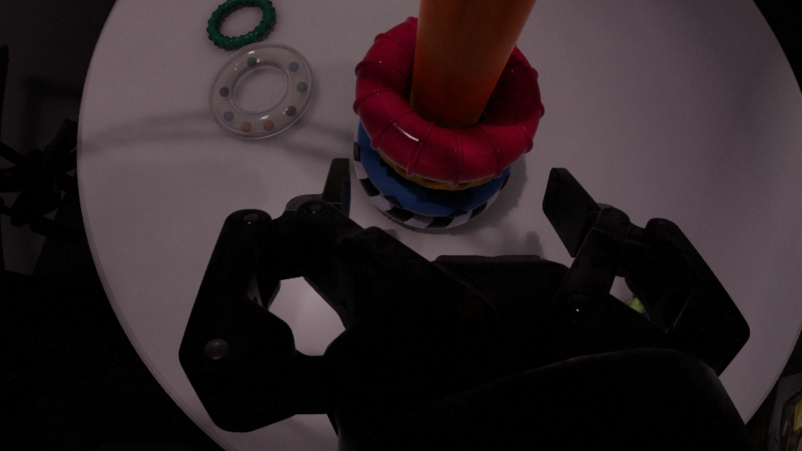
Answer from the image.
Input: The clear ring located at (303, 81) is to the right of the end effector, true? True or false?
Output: false
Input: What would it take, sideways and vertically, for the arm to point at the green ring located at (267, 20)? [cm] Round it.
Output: It needs 13 cm left and 6 cm up.
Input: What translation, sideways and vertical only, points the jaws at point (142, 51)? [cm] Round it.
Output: 26 cm left and 4 cm up, then it's aligned.
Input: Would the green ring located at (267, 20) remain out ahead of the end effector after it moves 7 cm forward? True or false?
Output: true
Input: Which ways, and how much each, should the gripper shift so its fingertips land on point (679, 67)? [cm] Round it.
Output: Roughly 28 cm right, 4 cm up and 17 cm forward.
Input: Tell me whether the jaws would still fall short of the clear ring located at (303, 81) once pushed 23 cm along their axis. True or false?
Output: false
